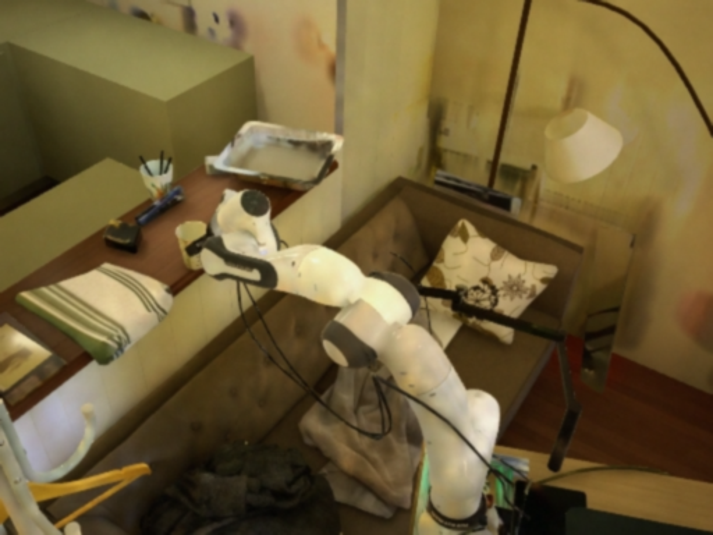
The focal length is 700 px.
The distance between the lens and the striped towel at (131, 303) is 1.8 m.
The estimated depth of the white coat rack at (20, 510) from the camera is 1.0 m.
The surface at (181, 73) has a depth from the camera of 3.2 m.
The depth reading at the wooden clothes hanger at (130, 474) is 1.3 m.
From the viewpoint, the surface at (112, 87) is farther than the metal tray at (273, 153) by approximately 0.8 m.
